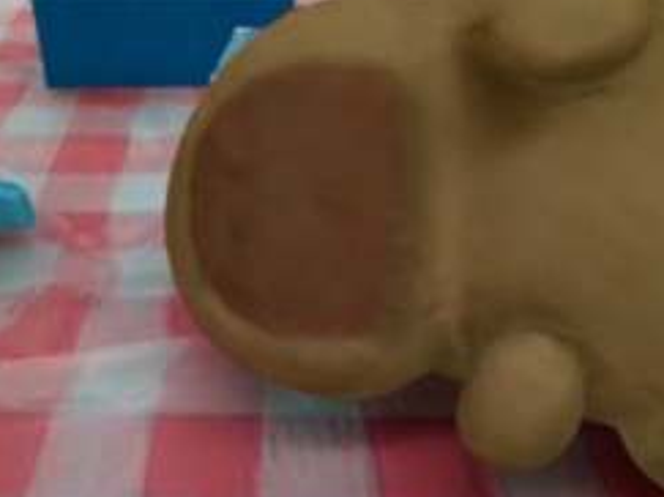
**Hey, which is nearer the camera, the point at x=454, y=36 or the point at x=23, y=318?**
point at x=454, y=36

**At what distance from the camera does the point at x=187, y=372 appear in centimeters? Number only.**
23.2

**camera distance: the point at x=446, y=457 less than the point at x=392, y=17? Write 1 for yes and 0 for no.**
0

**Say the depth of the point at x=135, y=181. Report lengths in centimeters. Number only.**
32.1

